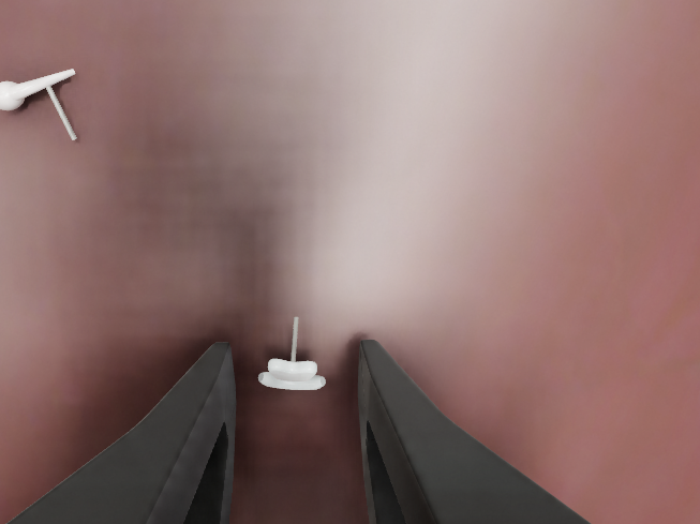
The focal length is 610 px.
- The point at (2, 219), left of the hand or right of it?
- left
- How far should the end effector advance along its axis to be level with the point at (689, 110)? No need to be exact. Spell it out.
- two centimetres
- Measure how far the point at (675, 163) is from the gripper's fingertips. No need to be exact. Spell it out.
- eight centimetres
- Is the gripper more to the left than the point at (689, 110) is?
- yes
